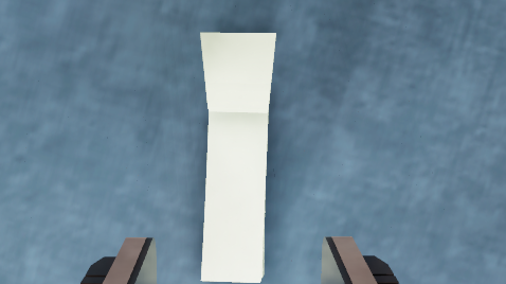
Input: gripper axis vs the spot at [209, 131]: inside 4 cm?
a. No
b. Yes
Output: b.
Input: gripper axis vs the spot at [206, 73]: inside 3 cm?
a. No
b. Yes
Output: a.
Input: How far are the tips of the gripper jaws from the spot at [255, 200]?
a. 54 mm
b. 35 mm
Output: a.
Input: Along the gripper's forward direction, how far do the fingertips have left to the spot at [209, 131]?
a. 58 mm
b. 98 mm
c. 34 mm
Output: a.
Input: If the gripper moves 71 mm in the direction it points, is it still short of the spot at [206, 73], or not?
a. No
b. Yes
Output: a.
